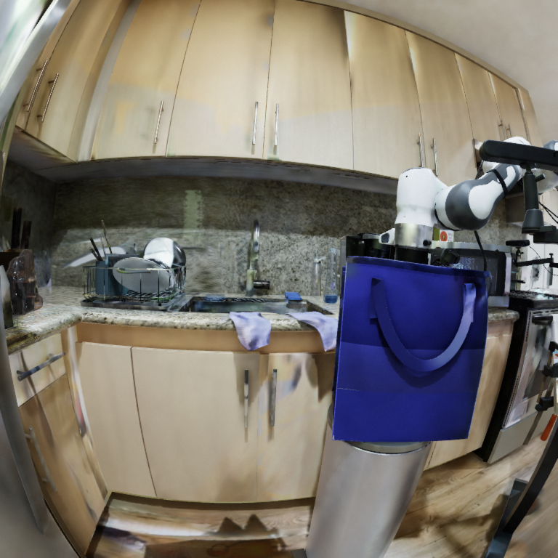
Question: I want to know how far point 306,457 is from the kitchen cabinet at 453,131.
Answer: 67.9 inches

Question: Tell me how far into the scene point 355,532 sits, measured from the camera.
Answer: 20.2 inches

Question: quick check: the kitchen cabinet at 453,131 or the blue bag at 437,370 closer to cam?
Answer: the blue bag

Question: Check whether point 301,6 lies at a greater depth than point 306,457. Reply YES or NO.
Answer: YES

